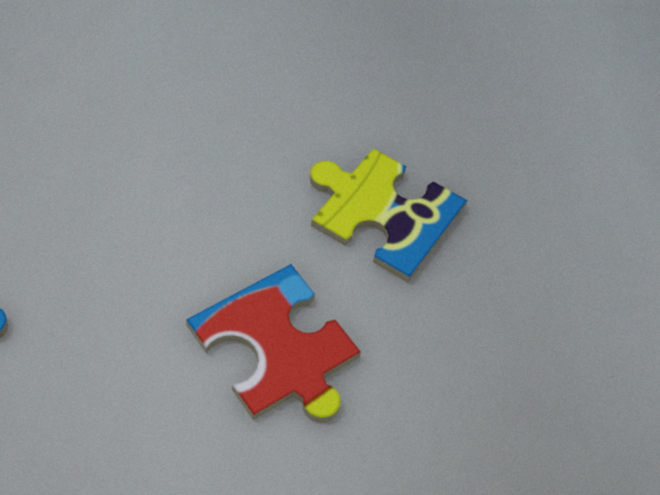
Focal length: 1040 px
Prompt: How far does the camera sit from the spot at pixel column 242, row 315? Use inches. Answer in JSON.
Response: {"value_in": 9.4}

Prompt: From this vantage point, how far off is the spot at pixel column 354, row 231? Use inches. Answer in JSON.
Response: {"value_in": 10.2}

Prompt: What is the distance between the spot at pixel column 400, row 163 and the spot at pixel column 430, row 202, measured point to point? Use inches. Answer in JSON.
Response: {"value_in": 0.6}

